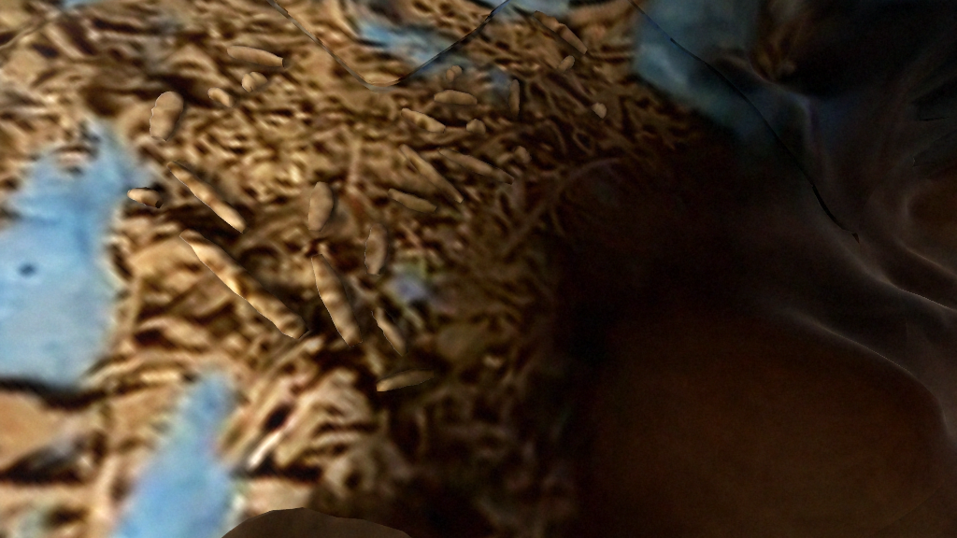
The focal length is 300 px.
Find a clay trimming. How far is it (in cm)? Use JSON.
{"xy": [252, 287], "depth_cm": 9.2}
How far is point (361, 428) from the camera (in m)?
0.093
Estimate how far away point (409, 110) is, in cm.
12.0
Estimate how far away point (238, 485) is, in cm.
8.3
